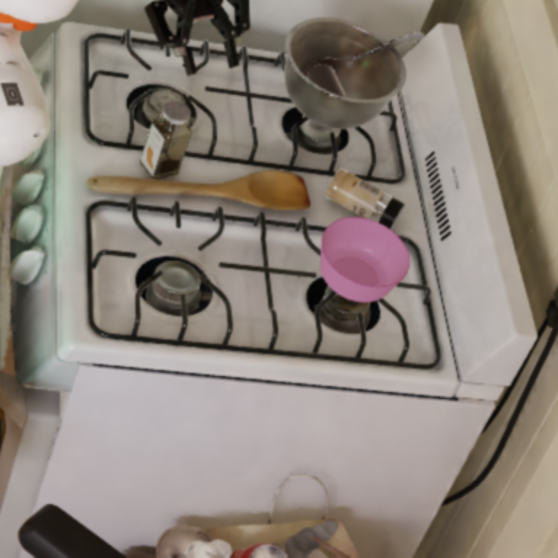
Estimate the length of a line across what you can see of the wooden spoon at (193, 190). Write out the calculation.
Physical span ≈ 29.6 cm
Edges: (93, 190), (307, 190)
Apparent span = 307 - 93 = 214 px
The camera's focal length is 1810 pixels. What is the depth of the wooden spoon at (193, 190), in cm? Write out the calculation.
Depth = focal length × physical span / apparent span = 1810 × 29.6 / 214 = 250.4 cm
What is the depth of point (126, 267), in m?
2.324
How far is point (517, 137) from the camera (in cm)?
257.0
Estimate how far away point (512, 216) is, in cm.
255.6
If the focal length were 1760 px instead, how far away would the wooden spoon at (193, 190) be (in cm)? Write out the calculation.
Depth = focal length × physical span / apparent span = 1760 × 29.6 / 214 = 243.4 cm
